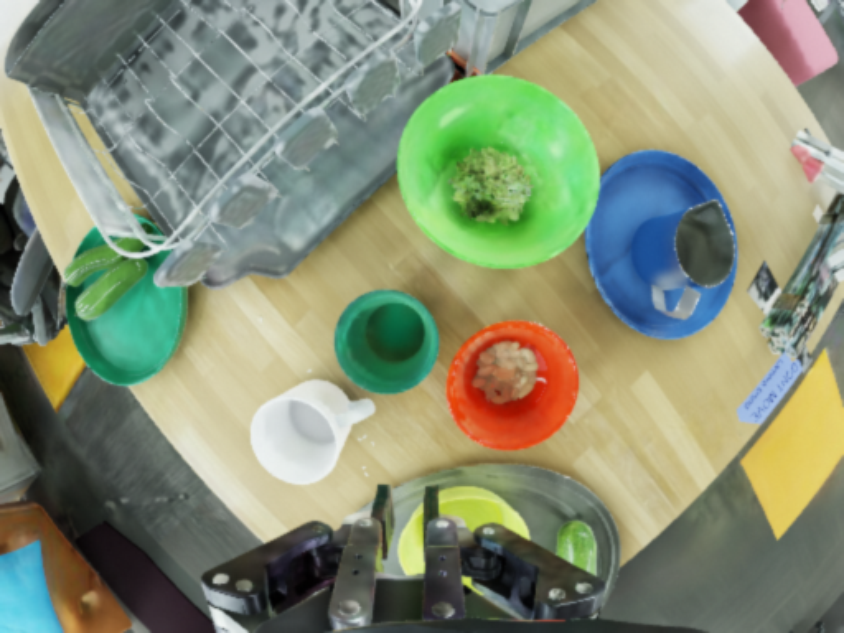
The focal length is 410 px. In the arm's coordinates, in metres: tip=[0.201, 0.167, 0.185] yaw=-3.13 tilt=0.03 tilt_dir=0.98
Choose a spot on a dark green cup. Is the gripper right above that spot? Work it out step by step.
Dark green cup: pixel (389, 353)
Where the gripper would land: (417, 408)
Gap right in the image: about -0.025 m
Gap up in the image: about 0.051 m
Image right, in the arm's axes = (cos(yaw), sin(yaw)) = (cos(-3.13), sin(-3.13)) = (-1.000, -0.012)
Image up, in the arm's axes = (-sin(yaw), cos(yaw)) = (0.012, -1.000)
Move = gap right * image right + gap up * image up = -0.025 * (-1.000, -0.012) + 0.051 * (0.012, -1.000) = (0.026, -0.051) m
New position = tip + move = (0.201, 0.167) + (0.026, -0.051) = (0.227, 0.116) m
Length of the move = sqrt(0.026^2 + (-0.051)^2) = 0.057 m
Lined up (within 0.02 m)? 0.057 >= 0.02, so no
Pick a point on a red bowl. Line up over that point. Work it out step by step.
Red bowl: pixel (498, 424)
Where the gripper would land: (417, 408)
Gap right in the image: about 0.072 m
Gap up in the image: about -0.010 m
Image right, in the arm's axes = (cos(yaw), sin(yaw)) = (cos(-3.13), sin(-3.13)) = (-1.000, -0.012)
Image up, in the arm's axes = (-sin(yaw), cos(yaw)) = (0.012, -1.000)
Move = gap right * image right + gap up * image up = 0.072 * (-1.000, -0.012) + (-0.010) * (0.012, -1.000) = (-0.072, 0.009) m
New position = tip + move = (0.201, 0.167) + (-0.072, 0.009) = (0.129, 0.176) m
Length of the move = sqrt((-0.072)^2 + 0.009^2) = 0.073 m
Lined up to begin with (within 0.02 m)? 0.073 >= 0.02, so no
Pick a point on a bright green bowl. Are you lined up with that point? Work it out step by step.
Bright green bowl: pixel (505, 126)
Where the gripper would land: (417, 408)
Gap right in the image: about 0.079 m
Gap up in the image: about 0.258 m
Image right, in the arm's axes = (cos(yaw), sin(yaw)) = (cos(-3.13), sin(-3.13)) = (-1.000, -0.012)
Image up, in the arm's axes = (-sin(yaw), cos(yaw)) = (0.012, -1.000)
Move = gap right * image right + gap up * image up = 0.079 * (-1.000, -0.012) + 0.258 * (0.012, -1.000) = (-0.076, -0.259) m
New position = tip + move = (0.201, 0.167) + (-0.076, -0.259) = (0.125, -0.092) m
Length of the move = sqrt((-0.076)^2 + (-0.259)^2) = 0.270 m
Lined up (within 0.02 m)? 0.270 >= 0.02, so no
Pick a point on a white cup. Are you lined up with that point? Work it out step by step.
White cup: pixel (305, 437)
Where the gripper would land: (417, 408)
Gap right in the image: about -0.108 m
Gap up in the image: about -0.032 m
Image right, in the arm's axes = (cos(yaw), sin(yaw)) = (cos(-3.13), sin(-3.13)) = (-1.000, -0.012)
Image up, in the arm's axes = (-sin(yaw), cos(yaw)) = (0.012, -1.000)
Move = gap right * image right + gap up * image up = -0.108 * (-1.000, -0.012) + (-0.032) * (0.012, -1.000) = (0.108, 0.033) m
New position = tip + move = (0.201, 0.167) + (0.108, 0.033) = (0.309, 0.200) m
Length of the move = sqrt(0.108^2 + 0.033^2) = 0.113 m
Lined up (within 0.02 m)? 0.113 >= 0.02, so no
